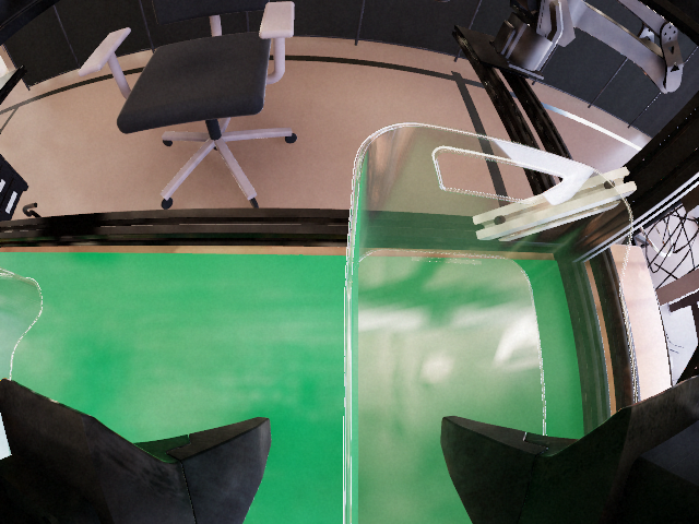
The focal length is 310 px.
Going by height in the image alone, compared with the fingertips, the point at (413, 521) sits lower.
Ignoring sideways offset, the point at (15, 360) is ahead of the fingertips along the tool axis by 2.0 inches.
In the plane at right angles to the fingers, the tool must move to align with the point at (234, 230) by 3.0 inches to the left and 3.5 inches up.
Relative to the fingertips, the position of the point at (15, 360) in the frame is higher.
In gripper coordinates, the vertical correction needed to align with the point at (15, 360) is 0.7 inches down.
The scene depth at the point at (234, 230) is 7.6 inches.
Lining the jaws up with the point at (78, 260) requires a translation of 8.7 inches to the left and 2.7 inches up.
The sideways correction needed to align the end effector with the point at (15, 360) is 10.9 inches to the left.
